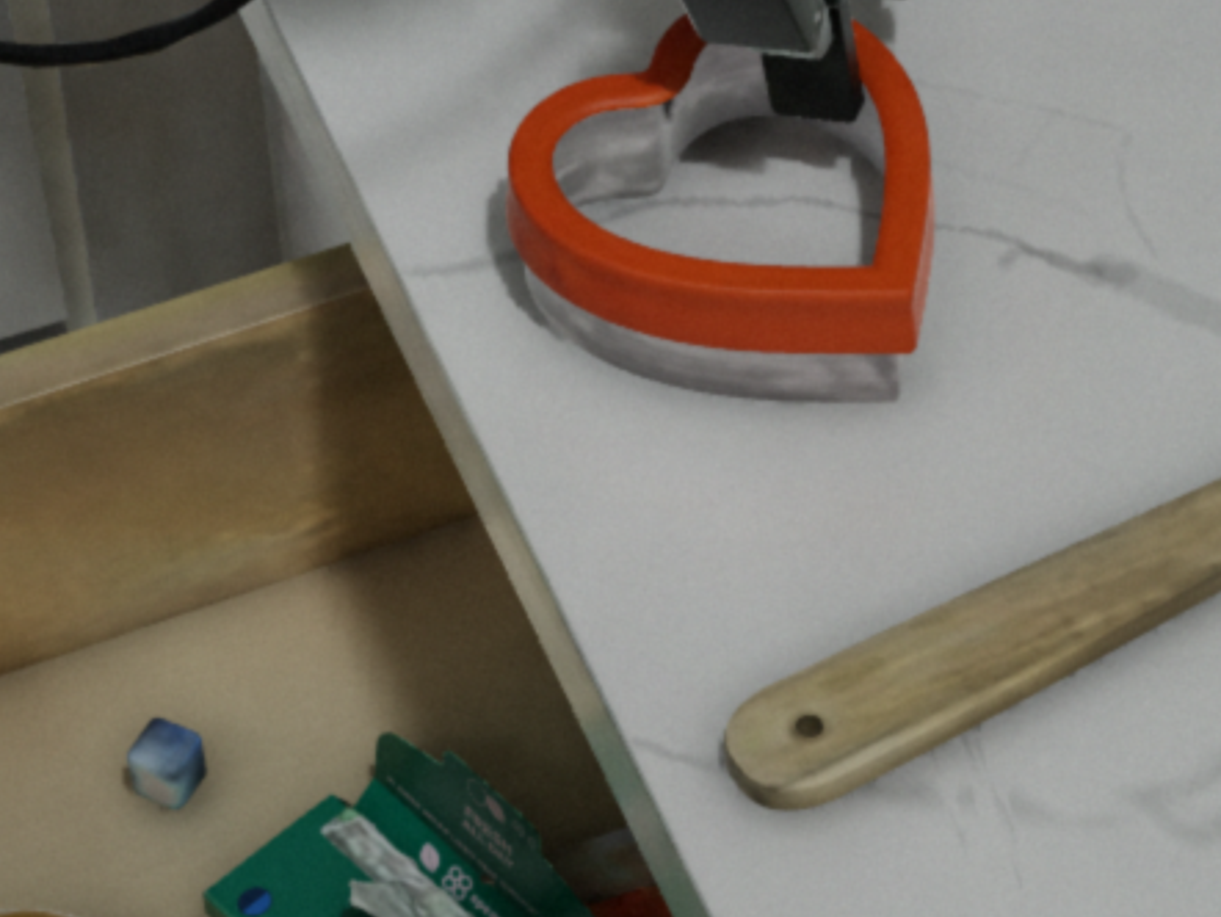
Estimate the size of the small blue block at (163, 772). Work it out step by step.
Physical size ~ 2.1 cm
Edge pixels: (152, 800), (182, 726)
Size in pixels = sqrt((182 - 152)**2 + (800 - 726)**2) = 80 px
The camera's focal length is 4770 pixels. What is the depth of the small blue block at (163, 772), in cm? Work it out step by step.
Distance = focal length * physical size / size in pixels = 4770 * 2.1 / 80 = 125.2 cm
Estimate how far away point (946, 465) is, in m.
1.08
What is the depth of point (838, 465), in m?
1.08
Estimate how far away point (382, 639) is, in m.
1.29
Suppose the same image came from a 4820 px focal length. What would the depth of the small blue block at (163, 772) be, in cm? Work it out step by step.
Distance = focal length * physical size / size in pixels = 4820 * 2.1 / 80 = 126.5 cm
